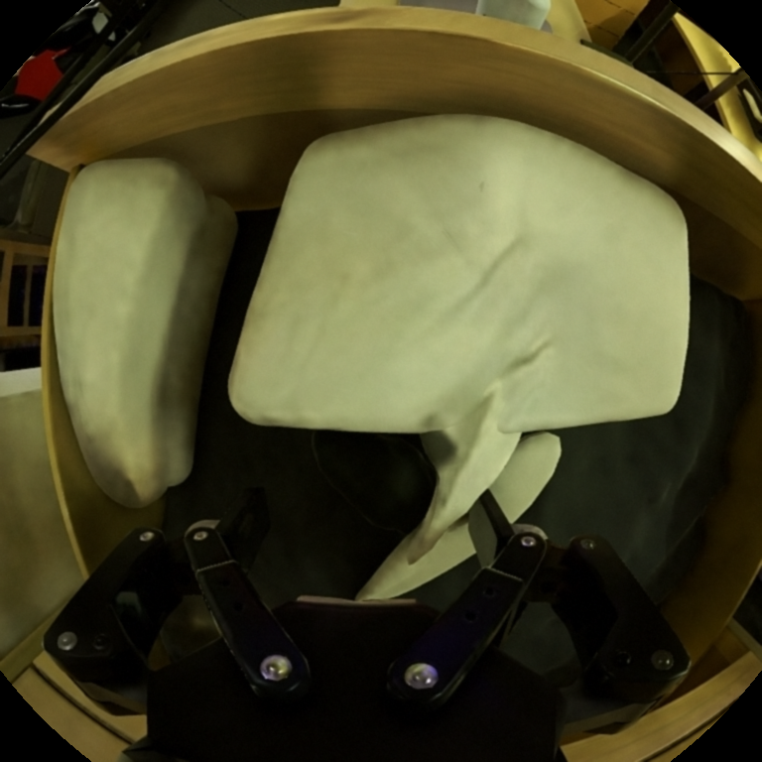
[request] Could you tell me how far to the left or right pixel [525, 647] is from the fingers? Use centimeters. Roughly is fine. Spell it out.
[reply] thirteen centimetres right
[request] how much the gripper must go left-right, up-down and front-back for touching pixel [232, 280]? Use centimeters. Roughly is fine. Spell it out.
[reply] eleven centimetres left, then eleven centimetres up, then eleven centimetres forward
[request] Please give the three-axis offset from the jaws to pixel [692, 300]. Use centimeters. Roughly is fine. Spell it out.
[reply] twenty-four centimetres right, then eleven centimetres up, then four centimetres forward
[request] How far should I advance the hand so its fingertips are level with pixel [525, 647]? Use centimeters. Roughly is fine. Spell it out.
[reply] three centimetres
